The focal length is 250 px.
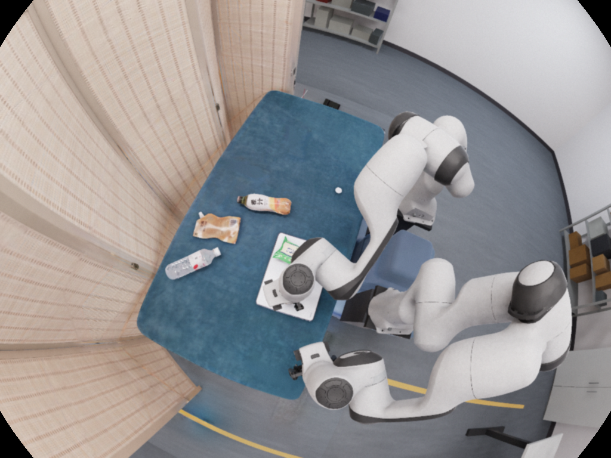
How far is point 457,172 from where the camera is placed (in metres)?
0.448

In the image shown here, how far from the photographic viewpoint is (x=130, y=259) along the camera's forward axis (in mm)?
706

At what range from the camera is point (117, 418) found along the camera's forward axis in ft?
1.699

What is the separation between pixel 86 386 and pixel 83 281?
453 mm

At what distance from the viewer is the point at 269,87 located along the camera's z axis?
1.266m

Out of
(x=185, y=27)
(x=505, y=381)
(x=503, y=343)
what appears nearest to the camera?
(x=505, y=381)

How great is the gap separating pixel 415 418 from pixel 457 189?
0.682 meters

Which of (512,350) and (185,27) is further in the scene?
(185,27)

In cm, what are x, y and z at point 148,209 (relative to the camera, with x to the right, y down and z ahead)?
(-73.9, -9.1, 98.8)

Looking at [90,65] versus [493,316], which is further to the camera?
[90,65]

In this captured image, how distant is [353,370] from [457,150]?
1.674 feet

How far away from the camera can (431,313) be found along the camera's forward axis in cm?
52.1

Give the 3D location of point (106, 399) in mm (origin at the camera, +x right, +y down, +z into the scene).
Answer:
(-768, 660, 554)

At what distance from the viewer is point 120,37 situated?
440 mm

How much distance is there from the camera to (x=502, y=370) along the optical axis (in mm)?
225

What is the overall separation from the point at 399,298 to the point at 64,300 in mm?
1074

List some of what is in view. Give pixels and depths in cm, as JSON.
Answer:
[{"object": "clear plastic water bottle", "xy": [190, 261], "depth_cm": 81.7}, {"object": "brown drink pouch", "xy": [221, 228], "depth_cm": 91.6}, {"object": "orange drink bottle", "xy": [250, 200], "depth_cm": 92.5}]

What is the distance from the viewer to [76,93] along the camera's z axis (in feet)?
1.461
